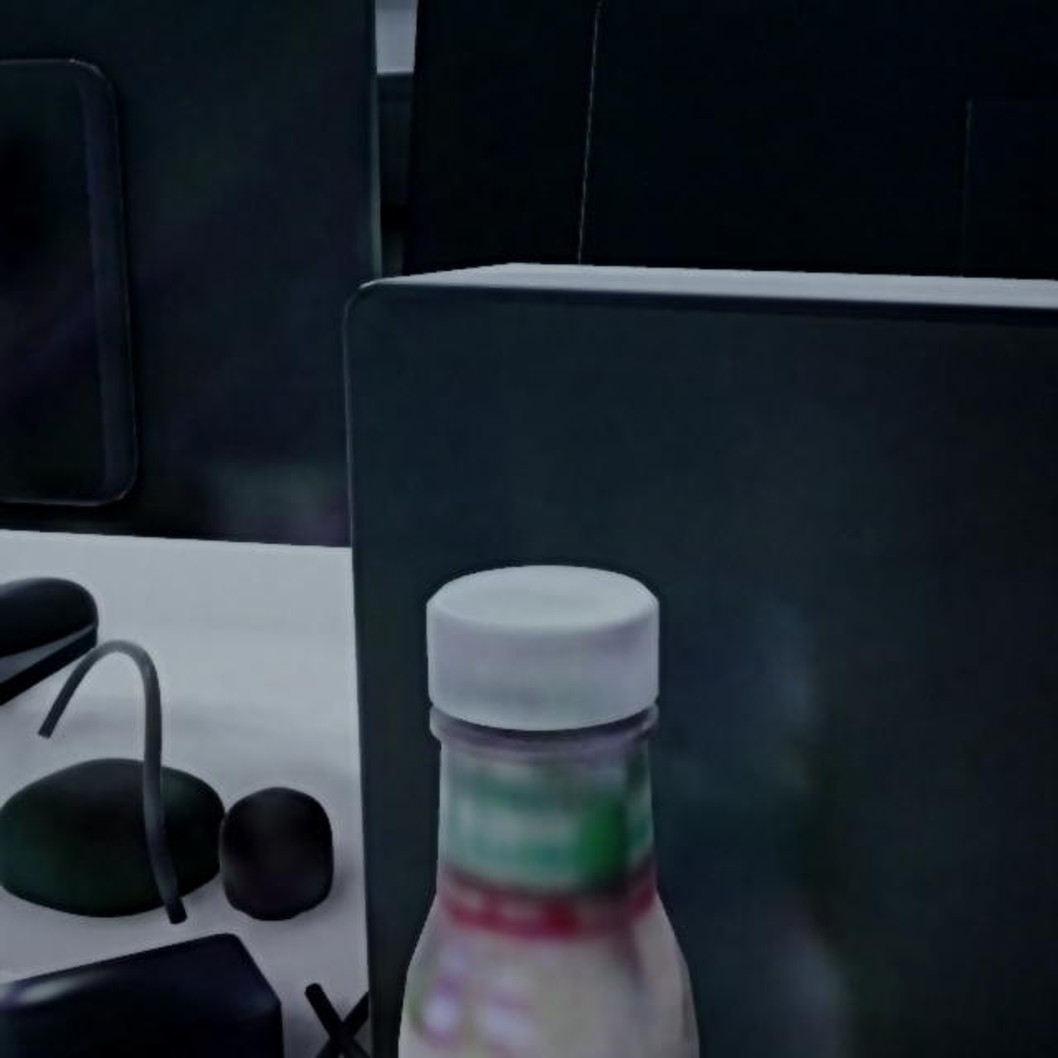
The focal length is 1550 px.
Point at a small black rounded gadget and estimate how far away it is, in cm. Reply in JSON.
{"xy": [296, 834], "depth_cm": 56.5}
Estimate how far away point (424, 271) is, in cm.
70.6
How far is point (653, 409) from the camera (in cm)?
36.5
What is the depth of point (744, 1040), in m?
0.389
